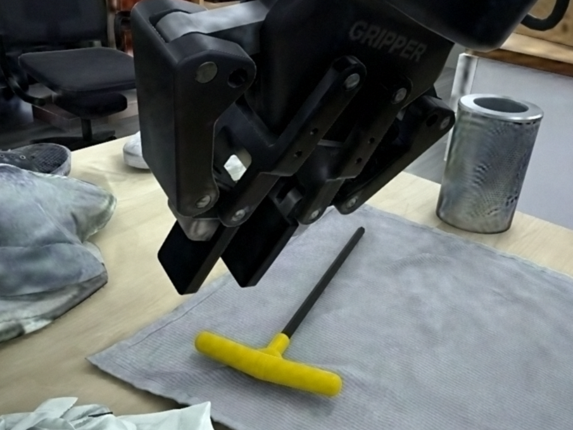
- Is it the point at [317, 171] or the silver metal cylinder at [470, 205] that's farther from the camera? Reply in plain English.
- Comparing the point at [317, 171] with the silver metal cylinder at [470, 205], the object at greater depth is the silver metal cylinder at [470, 205].
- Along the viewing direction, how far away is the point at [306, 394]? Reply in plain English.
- In camera coordinates, the point at [306, 394] has a depth of 18.2 inches.
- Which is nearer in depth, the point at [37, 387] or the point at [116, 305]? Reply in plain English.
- Between the point at [37, 387] and the point at [116, 305], the one closer to the camera is the point at [37, 387].
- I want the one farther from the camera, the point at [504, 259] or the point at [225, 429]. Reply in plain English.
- For the point at [504, 259] versus the point at [225, 429], the deeper object is the point at [504, 259].
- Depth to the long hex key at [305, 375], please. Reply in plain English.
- The long hex key at [305, 375] lies at roughly 17.7 inches from the camera.
